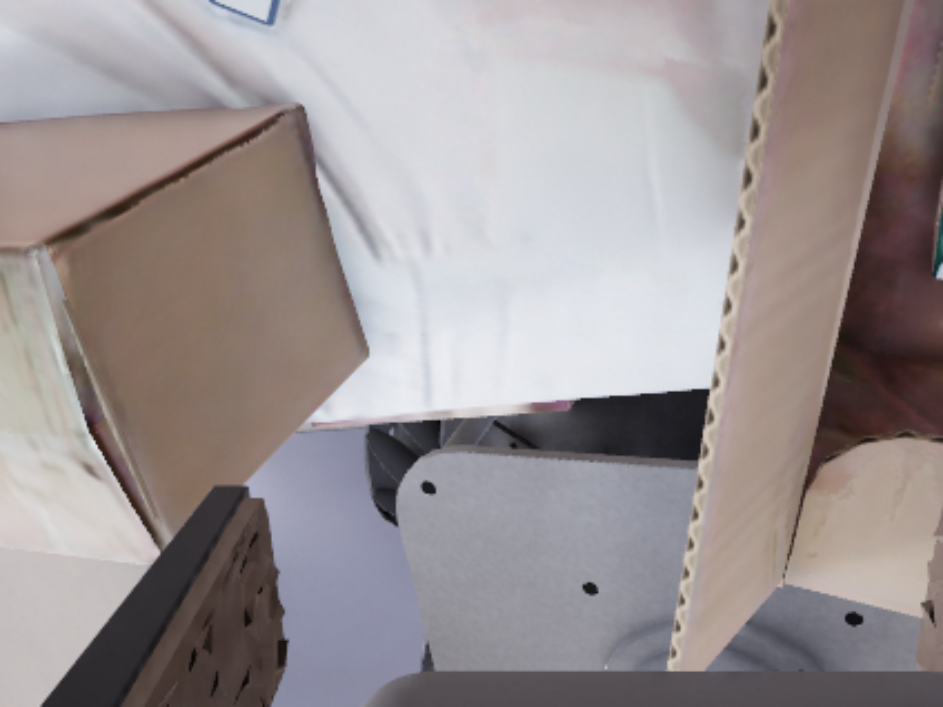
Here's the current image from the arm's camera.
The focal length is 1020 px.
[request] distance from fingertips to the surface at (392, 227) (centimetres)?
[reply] 31.1 centimetres
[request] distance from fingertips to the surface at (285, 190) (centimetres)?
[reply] 30.3 centimetres
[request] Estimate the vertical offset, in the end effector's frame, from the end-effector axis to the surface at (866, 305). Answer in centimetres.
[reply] down: 4.4 centimetres
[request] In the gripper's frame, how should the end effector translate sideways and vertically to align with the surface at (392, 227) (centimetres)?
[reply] left: 7.5 centimetres; down: 3.2 centimetres
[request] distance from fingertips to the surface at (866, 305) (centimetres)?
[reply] 26.2 centimetres
